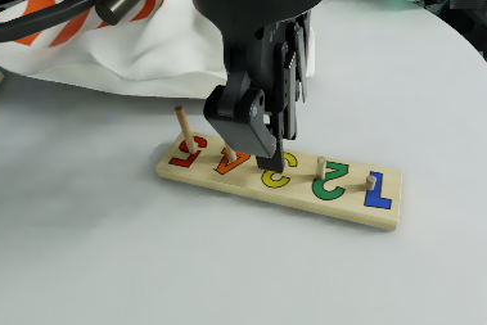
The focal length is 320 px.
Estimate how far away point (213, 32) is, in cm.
38.5
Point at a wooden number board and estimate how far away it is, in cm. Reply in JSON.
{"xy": [368, 184], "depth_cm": 25.8}
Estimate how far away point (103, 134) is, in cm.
35.4
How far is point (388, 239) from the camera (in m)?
0.25
